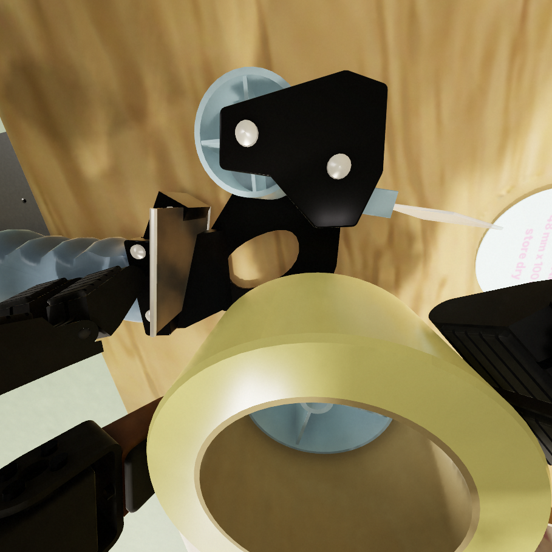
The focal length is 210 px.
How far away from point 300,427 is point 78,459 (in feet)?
0.28

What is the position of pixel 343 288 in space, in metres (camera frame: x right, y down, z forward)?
(0.024, 0.004, 0.074)

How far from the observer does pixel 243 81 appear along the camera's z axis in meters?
0.06

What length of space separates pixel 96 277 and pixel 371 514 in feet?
0.49

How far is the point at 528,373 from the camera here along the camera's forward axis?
5.2 cm

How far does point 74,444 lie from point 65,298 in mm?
51

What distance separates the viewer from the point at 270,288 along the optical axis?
0.275ft

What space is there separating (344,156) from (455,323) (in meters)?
0.06

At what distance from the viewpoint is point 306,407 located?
101mm

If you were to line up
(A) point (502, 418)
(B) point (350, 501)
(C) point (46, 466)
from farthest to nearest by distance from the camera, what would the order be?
(B) point (350, 501), (C) point (46, 466), (A) point (502, 418)

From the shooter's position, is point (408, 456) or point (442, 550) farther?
point (408, 456)

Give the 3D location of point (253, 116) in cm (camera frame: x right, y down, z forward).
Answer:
(-0.7, -5.1, 6.2)

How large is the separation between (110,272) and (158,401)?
0.06 metres

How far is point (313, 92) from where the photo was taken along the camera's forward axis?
58mm

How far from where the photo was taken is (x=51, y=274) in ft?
0.38

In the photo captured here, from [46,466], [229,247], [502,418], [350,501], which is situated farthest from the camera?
[229,247]

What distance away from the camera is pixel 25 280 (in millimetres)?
120

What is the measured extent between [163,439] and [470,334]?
9.3 cm

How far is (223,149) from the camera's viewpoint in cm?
6.6

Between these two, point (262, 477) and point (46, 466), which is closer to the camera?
point (46, 466)

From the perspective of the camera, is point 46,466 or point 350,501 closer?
point 46,466

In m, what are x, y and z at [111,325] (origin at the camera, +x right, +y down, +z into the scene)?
(-0.068, 0.019, 0.088)

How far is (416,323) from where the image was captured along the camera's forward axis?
2.51 inches
